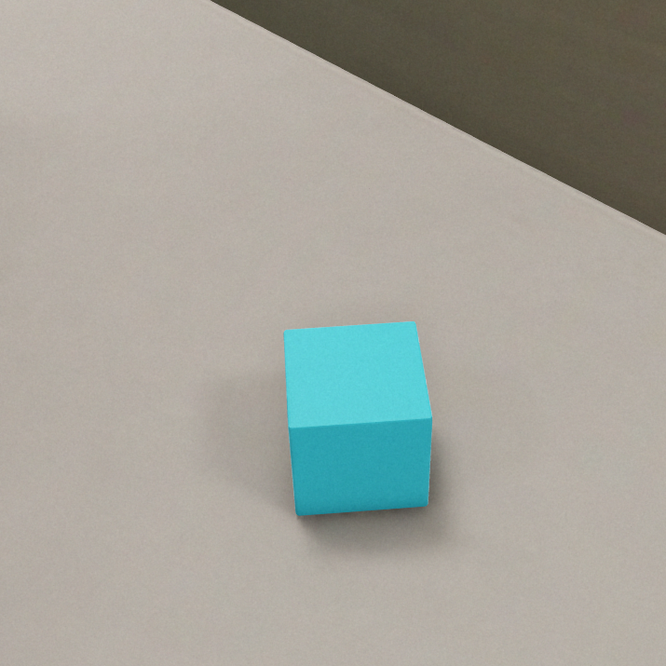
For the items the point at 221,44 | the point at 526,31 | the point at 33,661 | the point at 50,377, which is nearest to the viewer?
the point at 33,661

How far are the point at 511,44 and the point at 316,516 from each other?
3.476 feet

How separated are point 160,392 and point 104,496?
0.148ft

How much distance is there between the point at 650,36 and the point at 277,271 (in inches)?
34.22

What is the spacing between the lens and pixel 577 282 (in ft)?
1.301

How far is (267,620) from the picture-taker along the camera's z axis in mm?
298

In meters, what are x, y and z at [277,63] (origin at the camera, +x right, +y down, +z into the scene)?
(-0.026, -0.127, 0.517)

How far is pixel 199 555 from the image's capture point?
0.314 meters

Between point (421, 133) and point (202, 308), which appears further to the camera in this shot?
point (421, 133)

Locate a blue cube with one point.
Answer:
(345, 409)

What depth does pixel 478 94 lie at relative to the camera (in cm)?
136.2

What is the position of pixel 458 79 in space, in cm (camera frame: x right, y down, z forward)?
(15.8, -31.9, 137.3)

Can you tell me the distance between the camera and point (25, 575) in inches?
12.25

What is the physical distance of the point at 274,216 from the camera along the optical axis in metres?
0.430

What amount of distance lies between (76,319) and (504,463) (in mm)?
161

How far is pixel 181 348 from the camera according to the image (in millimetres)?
377

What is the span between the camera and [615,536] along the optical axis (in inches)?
12.37

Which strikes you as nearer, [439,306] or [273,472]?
[273,472]
